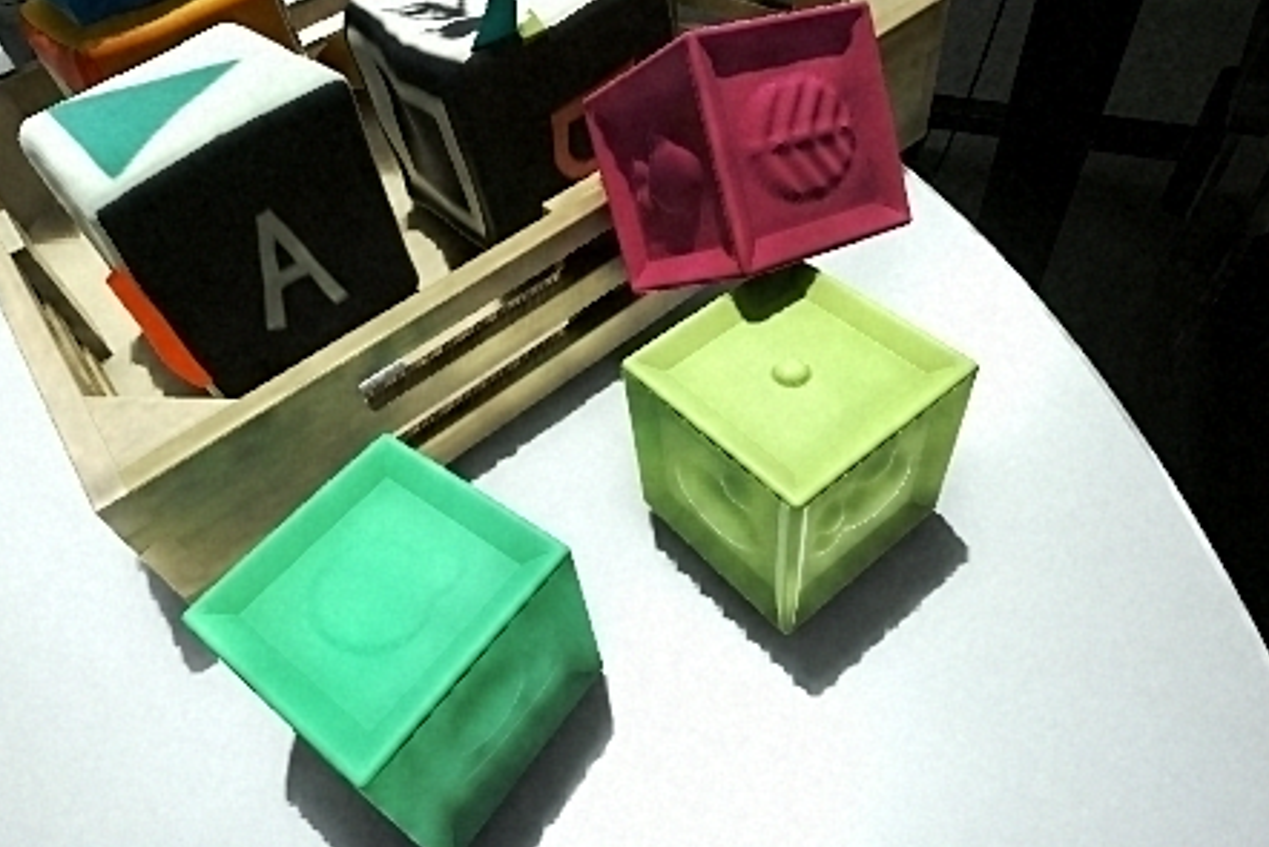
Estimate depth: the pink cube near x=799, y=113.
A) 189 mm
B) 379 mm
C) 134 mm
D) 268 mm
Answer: A
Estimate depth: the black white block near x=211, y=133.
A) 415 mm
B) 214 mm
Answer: B
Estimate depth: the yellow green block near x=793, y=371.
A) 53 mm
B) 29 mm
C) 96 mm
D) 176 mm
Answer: D
